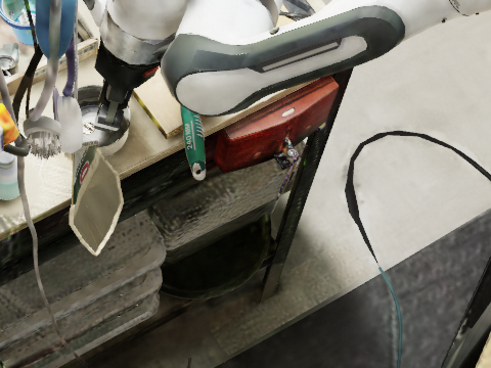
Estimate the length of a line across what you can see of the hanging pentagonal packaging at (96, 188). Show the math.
Real size ≈ 13.3 cm
Opposite edges: (94, 254), (99, 145)
Size in pixels = √((99 - 94)² + (254 - 145)²) = 109 px
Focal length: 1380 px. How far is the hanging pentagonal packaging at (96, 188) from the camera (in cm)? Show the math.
Depth = focal length · real size / size in pixels = 1380 · 13.3 / 109 = 168.4 cm
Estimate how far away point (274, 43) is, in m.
1.34
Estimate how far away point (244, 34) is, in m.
1.40
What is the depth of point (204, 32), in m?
1.39
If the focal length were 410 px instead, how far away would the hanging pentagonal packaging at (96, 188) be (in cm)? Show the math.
Depth = focal length · real size / size in pixels = 410 · 13.3 / 109 = 50.0 cm
